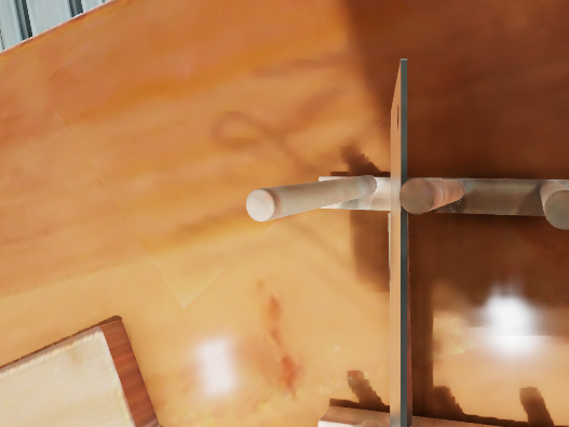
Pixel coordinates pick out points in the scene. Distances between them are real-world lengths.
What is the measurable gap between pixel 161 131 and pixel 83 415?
175mm

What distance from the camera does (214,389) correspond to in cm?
27.9

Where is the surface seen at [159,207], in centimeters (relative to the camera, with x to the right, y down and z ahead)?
(-7.1, -0.4, 29.5)

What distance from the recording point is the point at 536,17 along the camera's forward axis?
0.20 m

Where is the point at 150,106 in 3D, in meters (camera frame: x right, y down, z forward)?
(-0.077, -0.066, 0.297)

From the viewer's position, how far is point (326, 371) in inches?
9.72

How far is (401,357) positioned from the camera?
0.437ft

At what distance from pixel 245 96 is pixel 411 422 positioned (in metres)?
0.20

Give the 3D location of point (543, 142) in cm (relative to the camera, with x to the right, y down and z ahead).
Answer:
(12.5, -3.4, 19.5)

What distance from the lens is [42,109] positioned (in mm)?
336

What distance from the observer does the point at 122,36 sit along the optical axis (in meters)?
0.31

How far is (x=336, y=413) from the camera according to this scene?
23.5 cm

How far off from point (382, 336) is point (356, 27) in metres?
0.17

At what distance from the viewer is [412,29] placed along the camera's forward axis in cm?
22.3

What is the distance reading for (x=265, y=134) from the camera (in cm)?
26.2

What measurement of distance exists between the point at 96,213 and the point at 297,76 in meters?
0.16
